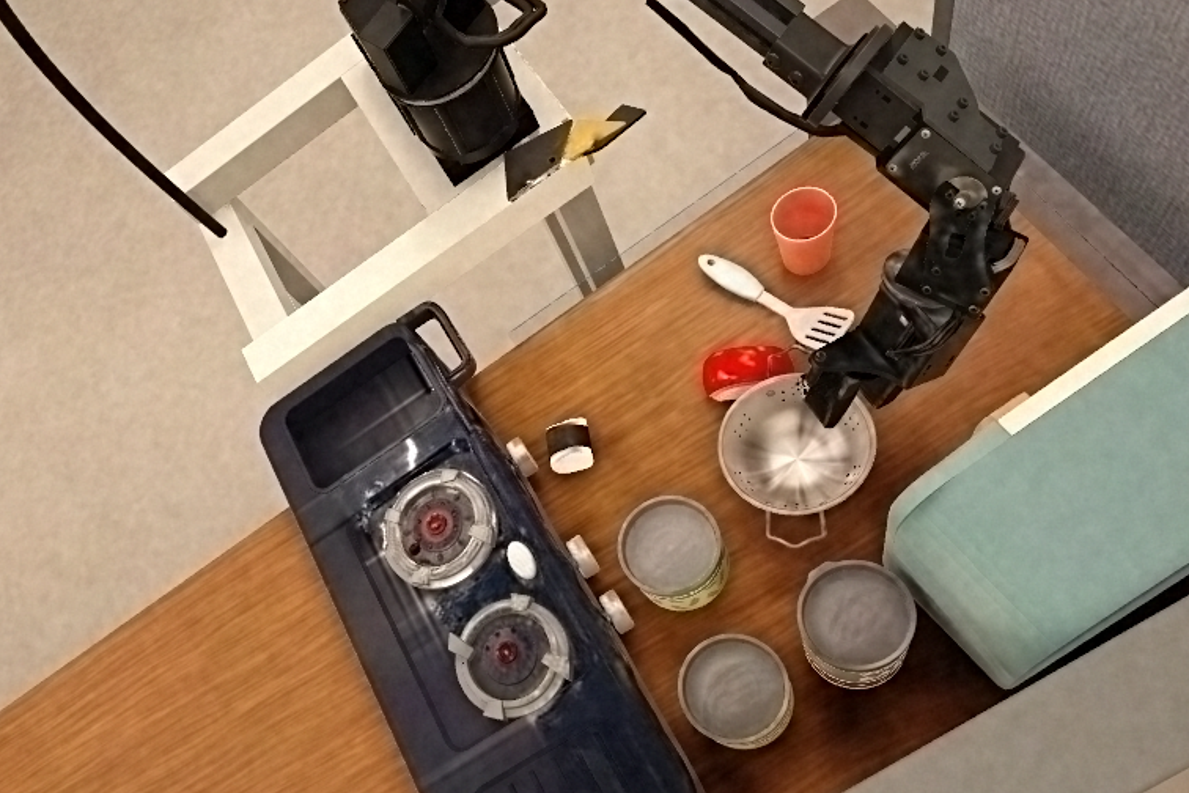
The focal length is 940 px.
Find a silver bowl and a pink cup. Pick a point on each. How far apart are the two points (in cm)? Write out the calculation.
Silver bowl: at (817, 463), depth ≈ 62.0 cm
Pink cup: at (796, 221), depth ≈ 66.5 cm
Offset across the image ≈ 17.4 cm
Depth offset = 66.5 - 62.0 = 4.5 cm
Total distance = √(offset across the image² + depth offset²) = √(17.4² + 4.5²) = 18.0 cm
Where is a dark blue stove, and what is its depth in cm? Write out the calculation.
Pixel: (428, 523)
Edges: (365, 676), (597, 572)
Span in pixels = √((597 - 365)² + (676 - 572)²) = 254 px
Physical span ≈ 17.4 cm
Distance = focal length · physical span / span in pixels = 940 · 17.4 / 254 = 64.4 cm
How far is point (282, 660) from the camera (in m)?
0.724
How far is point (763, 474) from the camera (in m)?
0.627
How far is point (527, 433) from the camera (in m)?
0.710
